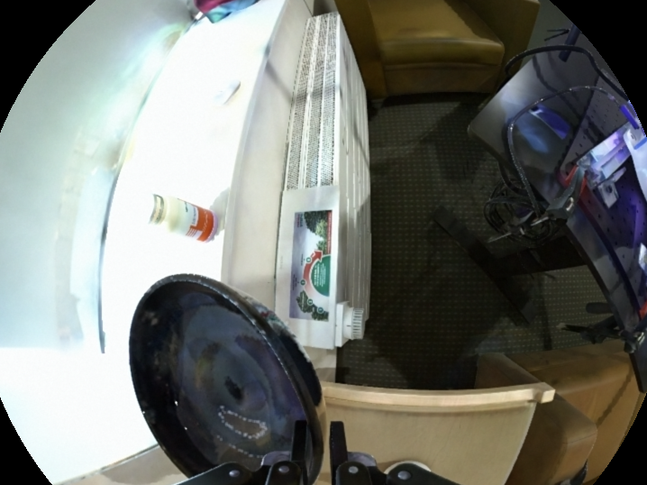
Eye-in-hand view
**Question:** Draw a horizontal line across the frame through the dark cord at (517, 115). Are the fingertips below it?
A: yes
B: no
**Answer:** A

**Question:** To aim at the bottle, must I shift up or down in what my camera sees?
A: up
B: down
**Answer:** A

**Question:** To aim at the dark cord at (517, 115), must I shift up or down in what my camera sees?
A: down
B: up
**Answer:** B

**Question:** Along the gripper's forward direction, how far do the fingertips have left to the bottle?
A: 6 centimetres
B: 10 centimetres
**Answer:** B

